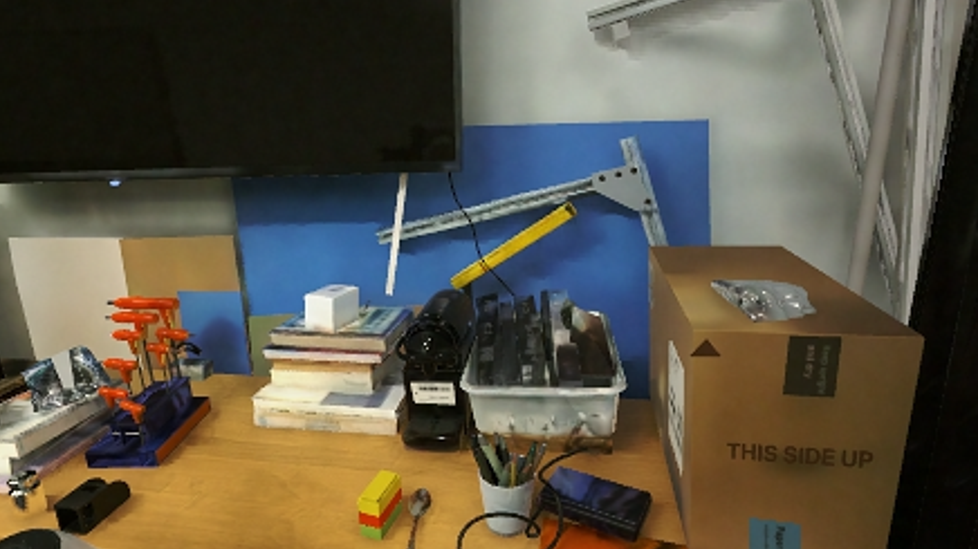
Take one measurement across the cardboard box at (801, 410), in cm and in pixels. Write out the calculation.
True size: about 38.5 cm
Edges: (650, 389), (908, 426)
Size in the image = sqrt((908 - 650)^2 + (426 - 389)^2) = 261 px
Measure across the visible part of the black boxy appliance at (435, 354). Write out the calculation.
True size: about 27.8 cm
Edges: (435, 294), (435, 452)
Size in the image = 452 - 294 = 158 px
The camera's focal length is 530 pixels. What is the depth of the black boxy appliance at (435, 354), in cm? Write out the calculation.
Distance = focal length * true size / size in the image = 530 * 27.8 / 158 = 93.3 cm
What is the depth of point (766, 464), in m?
0.62
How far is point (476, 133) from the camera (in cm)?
129.2
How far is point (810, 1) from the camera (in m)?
1.09
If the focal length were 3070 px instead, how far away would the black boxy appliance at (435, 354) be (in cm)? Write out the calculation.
Distance = focal length * true size / size in the image = 3070 * 27.8 / 158 = 540.2 cm
